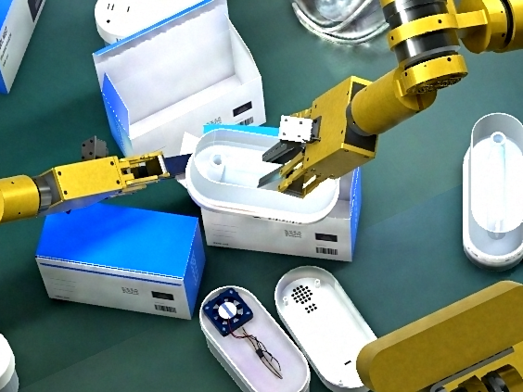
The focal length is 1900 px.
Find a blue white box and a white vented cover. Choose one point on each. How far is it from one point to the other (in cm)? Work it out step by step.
Blue white box: pixel (111, 246), depth ≈ 232.2 cm
White vented cover: pixel (332, 323), depth ≈ 236.4 cm
Gap in the image plane ≈ 28.9 cm
Depth gap = 236.4 - 232.2 = 4.2 cm
Total distance = √(gap in the image plane² + depth gap²) = √(28.9² + 4.2²) = 29.2 cm
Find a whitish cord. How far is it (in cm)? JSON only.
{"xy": [315, 30], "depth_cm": 256.0}
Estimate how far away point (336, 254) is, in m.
2.394
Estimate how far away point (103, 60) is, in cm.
237.8
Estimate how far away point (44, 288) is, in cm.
243.1
